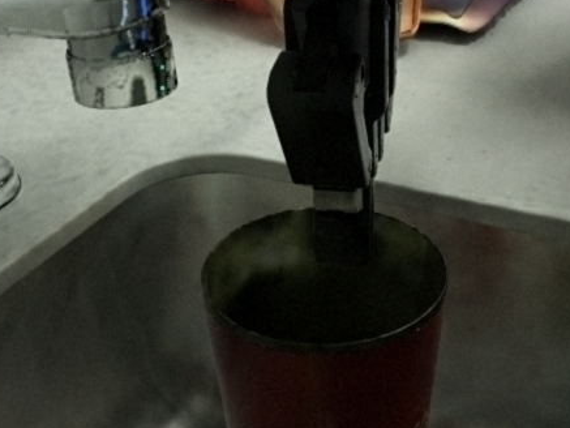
Input: What distance separates the faucet spout at (128, 31) from the camera? Use centimetres. Answer in JSON.
Output: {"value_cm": 20.2}
Input: Quick one: depth of the dark red tumbler at (292, 396)? Use centimetres. Answer in JSON.
Output: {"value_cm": 33.0}
Input: Can you tell how far pixel (166, 334) is from the camera? Use centimetres. Answer in JSON.
Output: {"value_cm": 52.9}
Input: Does pixel (380, 405) lie beyond 20 centimetres of the camera? Answer in JSON.
Output: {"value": true}
Input: Find the distance between pixel (241, 111) and the camera. Use centimetres. Answer in JSON.
Output: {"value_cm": 51.3}
Input: Pixel (277, 218) is how far from the camera? Use centimetres. Answer in JSON.
Output: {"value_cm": 38.8}
